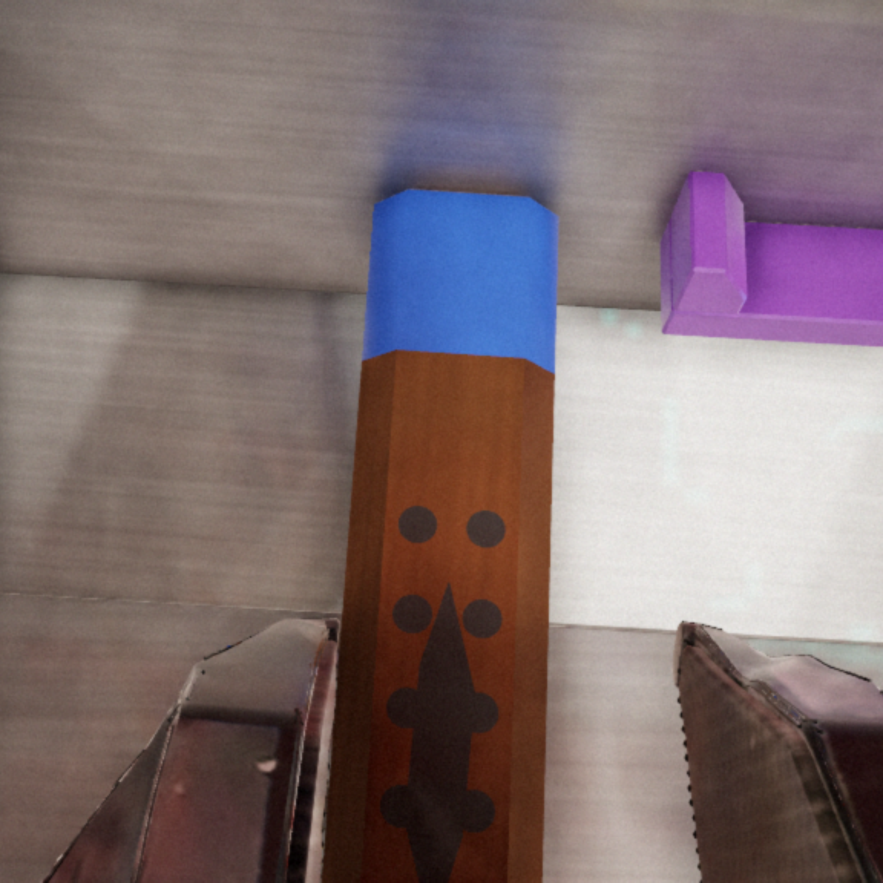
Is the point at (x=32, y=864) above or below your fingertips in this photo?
Below
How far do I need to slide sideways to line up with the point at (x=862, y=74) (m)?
Right 0.026 m
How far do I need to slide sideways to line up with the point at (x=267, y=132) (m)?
Left 0.021 m
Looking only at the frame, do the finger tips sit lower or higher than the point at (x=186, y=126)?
Lower
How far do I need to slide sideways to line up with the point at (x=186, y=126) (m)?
Left 0.028 m
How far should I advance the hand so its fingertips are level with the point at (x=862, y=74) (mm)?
21 mm
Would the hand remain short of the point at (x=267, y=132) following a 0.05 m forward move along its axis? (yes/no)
No
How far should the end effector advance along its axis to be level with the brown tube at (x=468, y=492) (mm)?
11 mm
